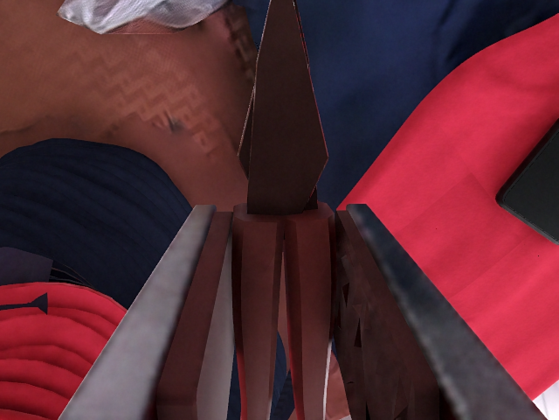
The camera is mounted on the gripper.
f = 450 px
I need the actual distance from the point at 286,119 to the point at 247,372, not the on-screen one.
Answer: 1.6 inches.
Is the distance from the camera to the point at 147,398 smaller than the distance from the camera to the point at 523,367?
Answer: Yes.
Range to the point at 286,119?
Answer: 2.5 inches.
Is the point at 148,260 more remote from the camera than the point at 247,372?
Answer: Yes.
